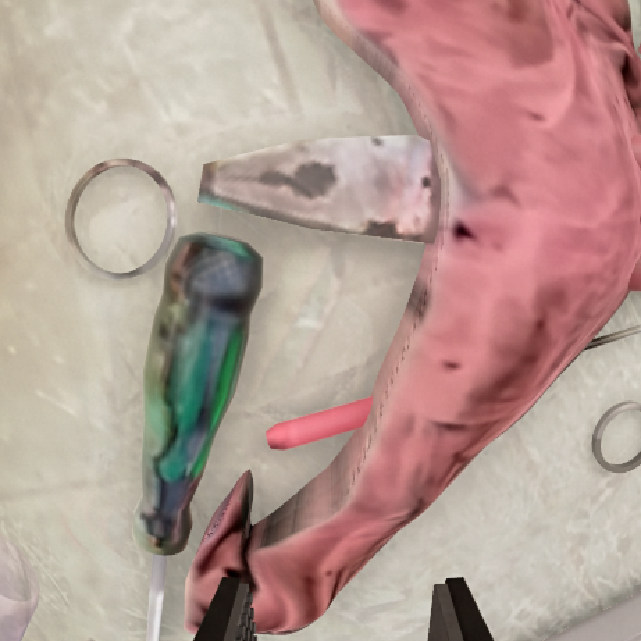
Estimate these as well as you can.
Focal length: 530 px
how far left right up down to get on the green handled screwdriver at pixel (195,388)
Answer:
left by 2 in, up by 2 in
How far are the pincers' tips from the thin pink handled screwdriver at pixel (352,412)?
Answer:
about 3 in
Does reaching point (455,102) mean moving the hand left or right?
Answer:
right
How far ahead of the fingertips is the green handled screwdriver at pixel (195,388), measured along the gripper's pointing direction?
Answer:
about 2 in
Based on the hand-eye camera, up or down to aim at point (455,102)?
Answer:
up
